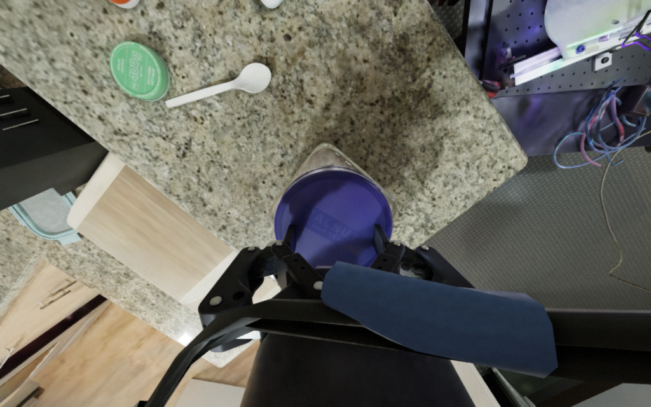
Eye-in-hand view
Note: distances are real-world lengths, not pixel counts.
<question>Can you measure pixel (433, 257) to pixel (37, 248)?</question>
<answer>0.890 m.</answer>
<question>how far away is pixel (275, 41) from the camera in this shot</question>
<answer>0.294 m.</answer>
<question>For pixel (400, 248) and pixel (421, 328), whose distance to the camera is larger?</question>
<answer>Pixel (400, 248).</answer>
<question>What distance is pixel (37, 248) from the camera at?</question>
<answer>0.522 m.</answer>
<question>Looking from the camera, how much further away is pixel (46, 117) than pixel (89, 13)?</question>
<answer>0.071 m.</answer>
<question>Quick one: depth of pixel (433, 257)?</question>
<answer>0.135 m.</answer>
<question>Pixel (421, 328) from pixel (400, 248), distance?</question>
<answer>0.130 m.</answer>
